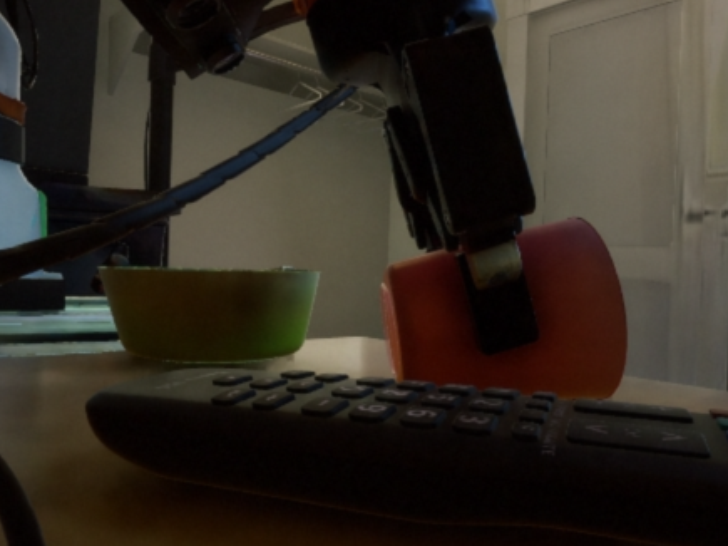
Of pixel (718, 533) and pixel (466, 131), the more remote from the camera is pixel (466, 131).
The depth of pixel (76, 419) exceeds that of the black remote control @ (461, 446) by 9 centimeters.
The 3D distance between the black remote control @ (461, 446) and pixel (466, 131) comes to 11 centimeters.
How much farther pixel (325, 12) is than pixel (77, 520) from the camera: 11 centimeters.
Pixel (435, 444) and the green bowl @ (226, 307) sit about 21 centimeters from each other.
A straight line from pixel (718, 533) to pixel (325, 12) would be 21 centimeters long.
From where the picture was taken, the green bowl @ (226, 307) is about 30 centimeters away.
